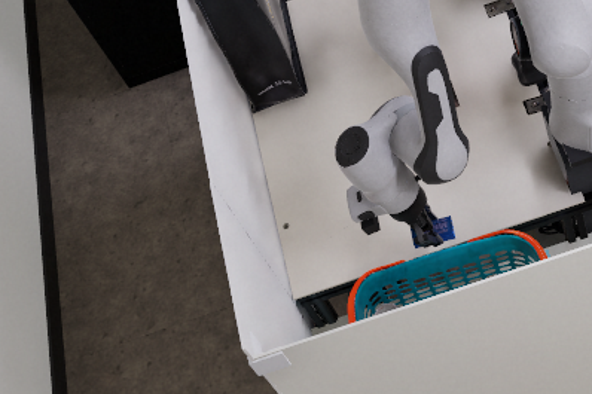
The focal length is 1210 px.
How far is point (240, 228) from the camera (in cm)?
212.2
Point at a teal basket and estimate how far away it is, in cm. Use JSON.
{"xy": [394, 274], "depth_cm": 228.5}
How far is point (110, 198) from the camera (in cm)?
369.1
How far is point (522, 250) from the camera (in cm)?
226.6
